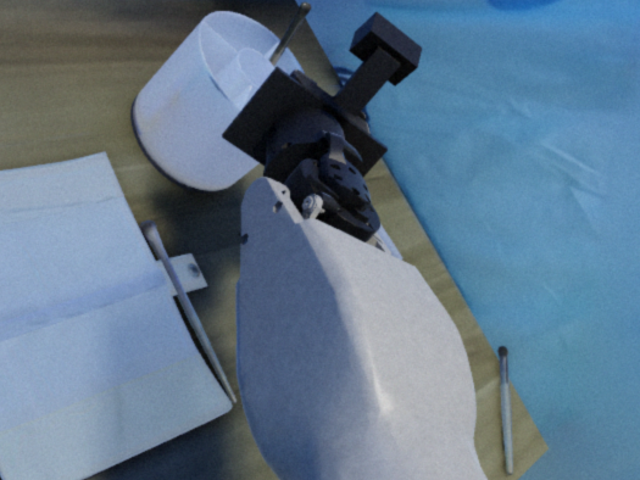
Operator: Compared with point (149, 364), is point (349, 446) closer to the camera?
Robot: yes
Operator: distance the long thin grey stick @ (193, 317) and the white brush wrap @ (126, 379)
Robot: 85 mm
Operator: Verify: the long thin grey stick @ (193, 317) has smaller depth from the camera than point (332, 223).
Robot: no
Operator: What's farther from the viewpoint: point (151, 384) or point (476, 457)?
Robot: point (151, 384)
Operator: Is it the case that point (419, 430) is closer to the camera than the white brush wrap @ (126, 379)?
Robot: yes
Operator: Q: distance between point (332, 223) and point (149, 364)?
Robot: 221 mm
